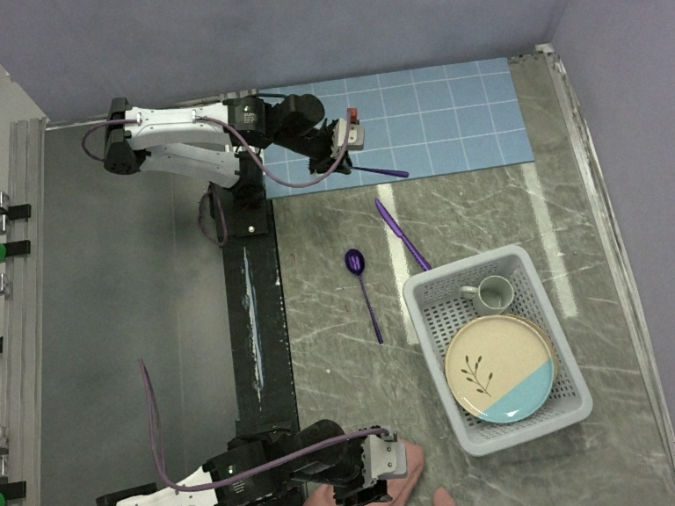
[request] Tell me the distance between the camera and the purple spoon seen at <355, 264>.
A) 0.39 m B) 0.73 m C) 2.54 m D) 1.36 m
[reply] D)
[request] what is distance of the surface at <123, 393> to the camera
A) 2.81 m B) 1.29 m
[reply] B)
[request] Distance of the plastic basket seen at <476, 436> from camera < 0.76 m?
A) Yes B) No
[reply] B)
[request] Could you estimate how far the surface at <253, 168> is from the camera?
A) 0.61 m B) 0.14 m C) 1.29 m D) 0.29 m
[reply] C)
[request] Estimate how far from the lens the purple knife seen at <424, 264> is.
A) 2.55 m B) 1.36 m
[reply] B)
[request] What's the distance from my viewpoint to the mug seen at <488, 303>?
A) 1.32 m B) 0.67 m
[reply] A)
